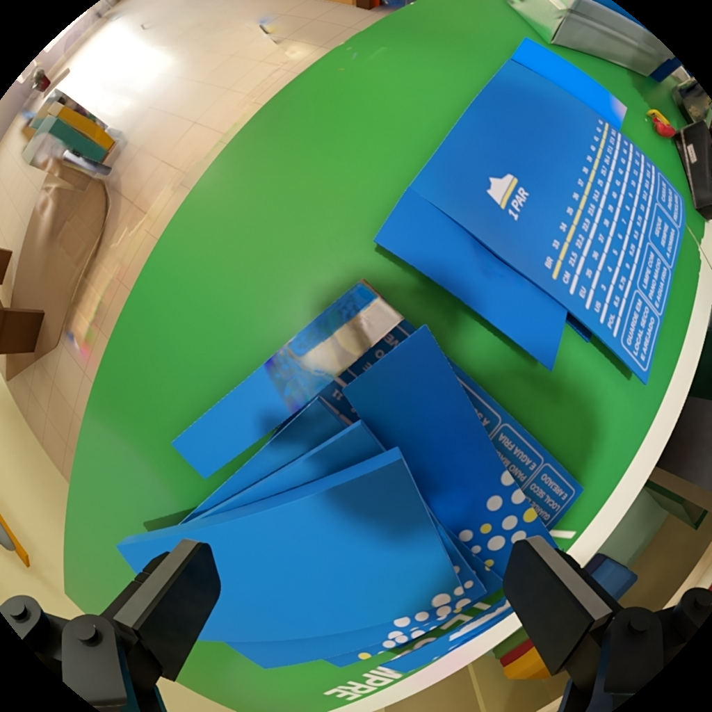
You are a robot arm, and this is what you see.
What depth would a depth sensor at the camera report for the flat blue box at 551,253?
The z-distance from the camera to the flat blue box at 551,253 is 215 millimetres.
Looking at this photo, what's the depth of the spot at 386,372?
Seen from the camera, the spot at 386,372 lies at a depth of 206 millimetres.
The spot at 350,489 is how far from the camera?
In camera coordinates, the spot at 350,489 has a depth of 178 millimetres.
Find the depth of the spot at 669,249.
The estimated depth of the spot at 669,249 from the camera is 201 millimetres.
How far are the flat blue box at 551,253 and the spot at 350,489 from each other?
The real-world distance between the flat blue box at 551,253 and the spot at 350,489 is approximately 249 millimetres.
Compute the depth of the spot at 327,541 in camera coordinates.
The depth at the spot at 327,541 is 181 millimetres.
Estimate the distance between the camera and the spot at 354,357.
From the lens, the spot at 354,357 is about 206 millimetres away.
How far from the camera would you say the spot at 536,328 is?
From the lens, the spot at 536,328 is about 207 millimetres away.
